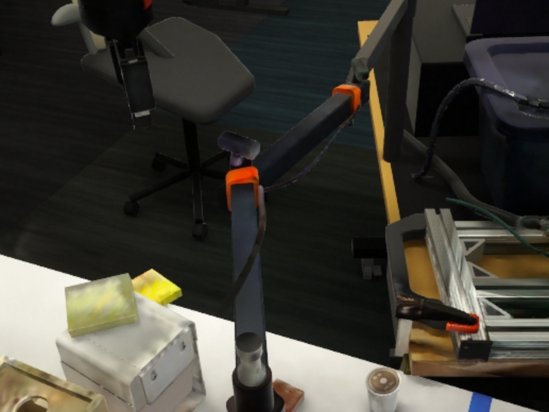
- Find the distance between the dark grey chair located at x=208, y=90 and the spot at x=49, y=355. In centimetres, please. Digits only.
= 126.6
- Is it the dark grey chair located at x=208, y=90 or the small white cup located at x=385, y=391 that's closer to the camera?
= small white cup
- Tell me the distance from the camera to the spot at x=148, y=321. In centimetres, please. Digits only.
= 76.2
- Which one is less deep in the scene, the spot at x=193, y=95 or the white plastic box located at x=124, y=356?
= white plastic box located at x=124, y=356
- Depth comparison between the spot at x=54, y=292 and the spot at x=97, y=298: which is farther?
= spot at x=54, y=292
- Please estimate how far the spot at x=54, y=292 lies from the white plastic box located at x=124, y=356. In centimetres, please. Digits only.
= 35.2
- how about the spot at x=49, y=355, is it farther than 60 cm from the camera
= Yep
